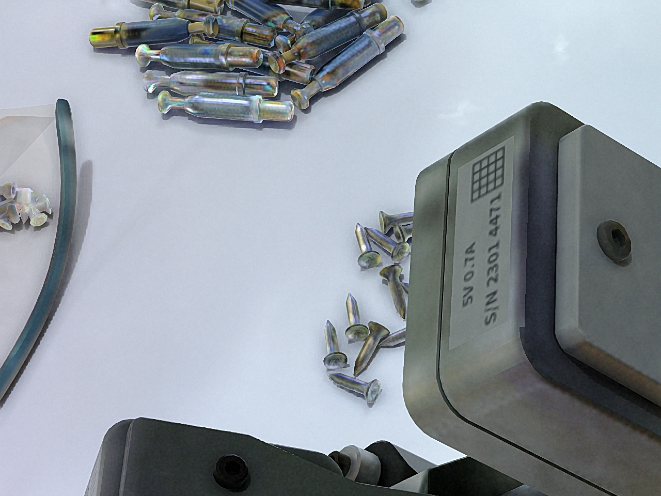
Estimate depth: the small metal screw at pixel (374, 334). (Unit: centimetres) About 56.6 centimetres.
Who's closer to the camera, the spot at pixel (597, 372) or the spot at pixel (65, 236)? The spot at pixel (597, 372).
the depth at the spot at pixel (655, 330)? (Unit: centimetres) About 26.6 centimetres.
